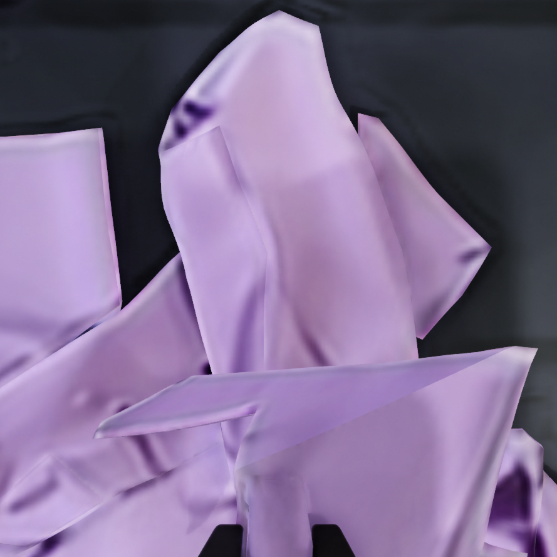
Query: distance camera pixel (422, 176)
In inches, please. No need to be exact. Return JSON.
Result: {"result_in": 8}
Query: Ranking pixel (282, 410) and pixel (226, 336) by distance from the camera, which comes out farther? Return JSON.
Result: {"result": "pixel (226, 336)"}
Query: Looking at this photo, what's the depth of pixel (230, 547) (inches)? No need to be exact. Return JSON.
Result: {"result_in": 5}
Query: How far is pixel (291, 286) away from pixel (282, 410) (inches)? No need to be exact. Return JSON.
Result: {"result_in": 3}
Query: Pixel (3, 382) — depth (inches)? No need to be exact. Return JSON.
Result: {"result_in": 8}
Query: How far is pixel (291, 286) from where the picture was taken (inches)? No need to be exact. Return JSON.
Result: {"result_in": 8}
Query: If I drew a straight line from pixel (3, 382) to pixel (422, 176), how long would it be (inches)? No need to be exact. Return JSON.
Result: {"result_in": 5}
